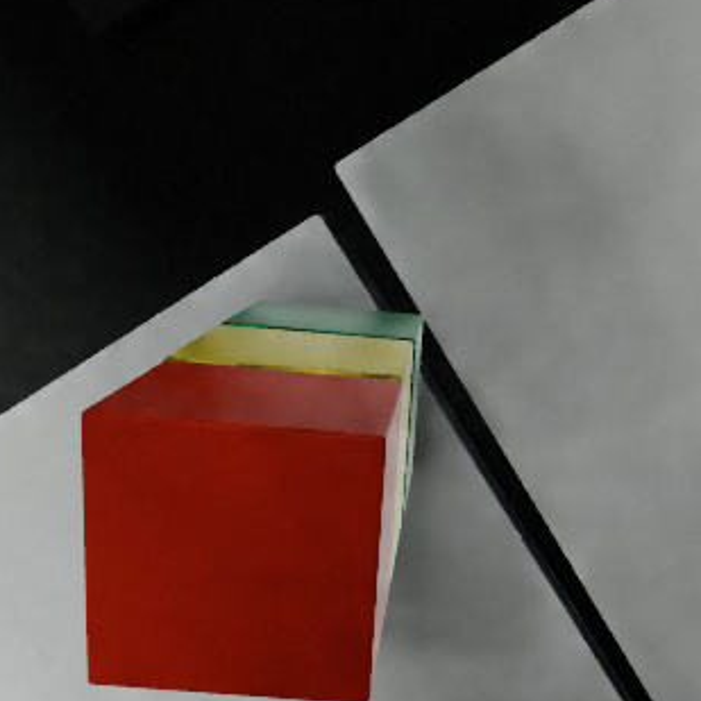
Query: Estimate the distance between the camera and the yellow cube near (325,352). (Unit: centimeters) Number only.
Result: 24.1
Query: Estimate the distance between the camera and the spot at pixel (193,556). (Unit: centimeters) Number only.
Result: 17.7
Query: Estimate the distance between the camera and the spot at pixel (384,123). (Unit: centimeters) Number only.
Result: 103.2
Query: Estimate the distance between the camera and the spot at pixel (100,339). (Unit: centimeters) Number only.
Result: 109.5
Query: Estimate the distance between the camera and the spot at pixel (659,69). (Unit: centimeters) Number only.
Result: 29.8
Query: Estimate the distance between the camera and the red cube near (230,463). (Unit: centimeters) Number only.
Result: 17.3
Query: How far away from the viewer does the spot at pixel (665,94) sit, in centimeters? Number only.
Result: 29.9
